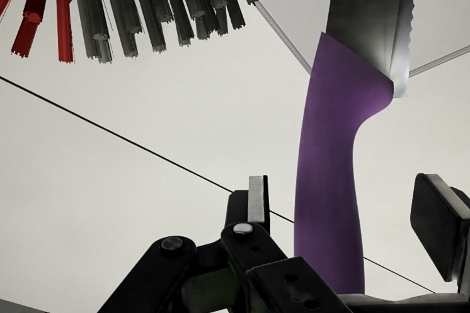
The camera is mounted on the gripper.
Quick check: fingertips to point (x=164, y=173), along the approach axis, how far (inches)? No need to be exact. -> approximately 14 inches
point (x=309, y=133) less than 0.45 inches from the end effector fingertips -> no
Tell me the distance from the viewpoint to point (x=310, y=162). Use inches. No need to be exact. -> approximately 7 inches
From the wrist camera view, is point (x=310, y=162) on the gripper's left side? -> yes
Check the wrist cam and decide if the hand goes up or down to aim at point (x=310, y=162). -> up
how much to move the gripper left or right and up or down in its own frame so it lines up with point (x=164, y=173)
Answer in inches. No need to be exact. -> left by 6 inches, down by 5 inches
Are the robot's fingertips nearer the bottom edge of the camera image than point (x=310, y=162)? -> yes
